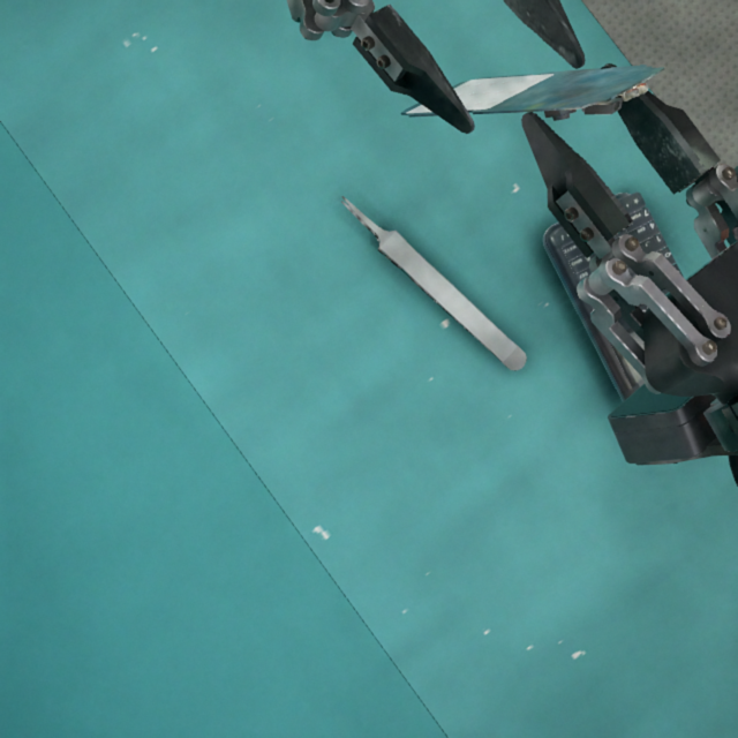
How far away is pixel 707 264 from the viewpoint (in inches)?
26.55

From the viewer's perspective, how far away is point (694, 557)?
35.40 inches

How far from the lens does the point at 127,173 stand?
3.047 ft

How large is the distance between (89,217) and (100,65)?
8.4 centimetres

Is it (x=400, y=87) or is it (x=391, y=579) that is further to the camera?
(x=391, y=579)

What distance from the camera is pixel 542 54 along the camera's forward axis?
3.033 feet

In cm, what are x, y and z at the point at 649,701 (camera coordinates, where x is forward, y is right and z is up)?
(89.4, 14.7, -17.4)

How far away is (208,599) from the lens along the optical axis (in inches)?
35.75

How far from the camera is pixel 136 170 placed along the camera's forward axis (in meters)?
0.929

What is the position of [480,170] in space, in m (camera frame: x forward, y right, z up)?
(0.921, 0.060, 0.107)

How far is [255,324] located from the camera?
91.9cm

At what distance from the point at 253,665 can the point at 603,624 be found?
186 mm

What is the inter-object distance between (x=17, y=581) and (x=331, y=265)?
238 millimetres

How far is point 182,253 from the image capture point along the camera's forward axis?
0.924 meters

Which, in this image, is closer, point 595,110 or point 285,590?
point 595,110

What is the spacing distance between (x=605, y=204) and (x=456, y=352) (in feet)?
0.845

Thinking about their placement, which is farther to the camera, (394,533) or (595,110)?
(394,533)

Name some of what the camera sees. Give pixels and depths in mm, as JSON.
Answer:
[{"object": "blue circuit board", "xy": [552, 96], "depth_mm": 686}, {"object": "silver tweezers", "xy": [430, 285], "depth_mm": 906}]
